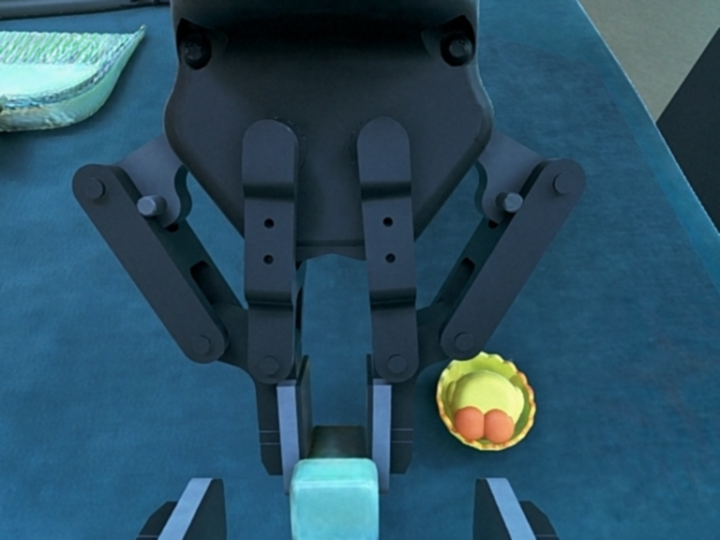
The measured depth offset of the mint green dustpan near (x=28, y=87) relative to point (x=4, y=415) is 106 millimetres.
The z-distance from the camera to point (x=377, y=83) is 113 millimetres.
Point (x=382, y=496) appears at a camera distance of 215 millimetres.
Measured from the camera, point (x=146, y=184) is 125 millimetres away.
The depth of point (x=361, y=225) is 121 millimetres.
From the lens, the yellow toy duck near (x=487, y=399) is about 210 millimetres away.
